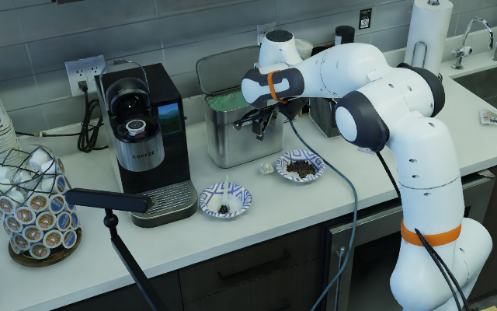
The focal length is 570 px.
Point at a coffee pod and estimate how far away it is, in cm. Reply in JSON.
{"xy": [57, 203], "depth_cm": 141.8}
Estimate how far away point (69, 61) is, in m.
1.737
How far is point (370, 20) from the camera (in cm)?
211.0
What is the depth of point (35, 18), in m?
1.629
